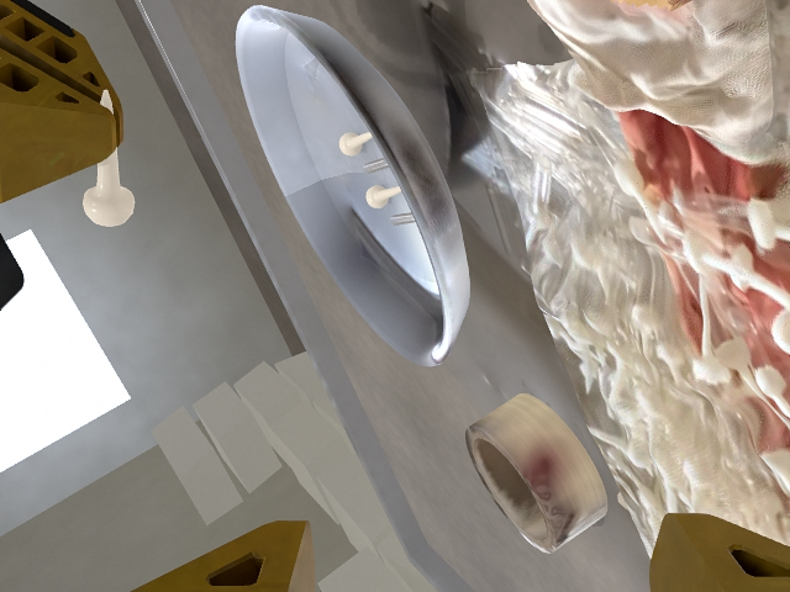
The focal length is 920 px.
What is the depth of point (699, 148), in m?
0.314
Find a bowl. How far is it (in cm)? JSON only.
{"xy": [322, 82], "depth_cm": 63.0}
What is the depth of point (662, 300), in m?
0.373
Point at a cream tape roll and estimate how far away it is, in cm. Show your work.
Position in the image: (554, 474)
Edges: (493, 410), (580, 532)
Span in the image = sqrt((580 - 493)^2 + (532 - 410)^2) = 150 px
Physical span: about 9.3 cm
Distance from the camera = focal length * physical span / span in the image = 920 * 9.3 / 150 = 57.0 cm
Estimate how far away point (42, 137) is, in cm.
26.2
